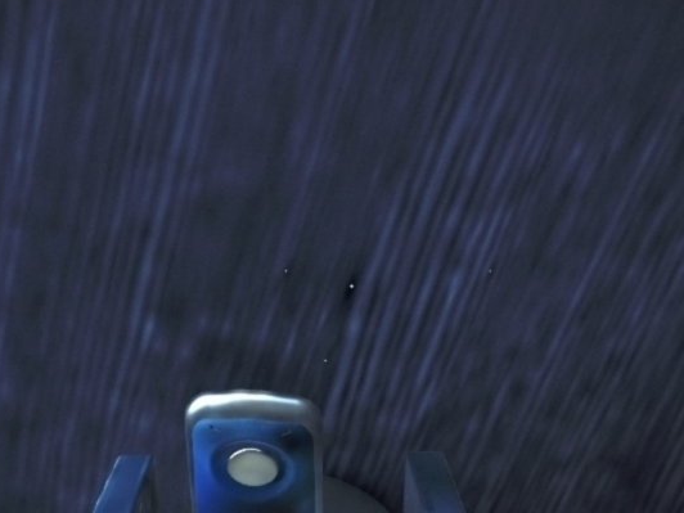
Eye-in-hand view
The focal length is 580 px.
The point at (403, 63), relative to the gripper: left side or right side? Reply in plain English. Right!
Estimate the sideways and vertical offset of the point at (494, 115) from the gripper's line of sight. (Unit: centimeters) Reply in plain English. Shift it 5.1 cm to the right and 7.5 cm up.
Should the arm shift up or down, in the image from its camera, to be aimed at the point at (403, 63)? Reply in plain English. In the picture, up.
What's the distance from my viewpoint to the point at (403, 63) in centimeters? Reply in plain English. Roughly 13.6 cm.
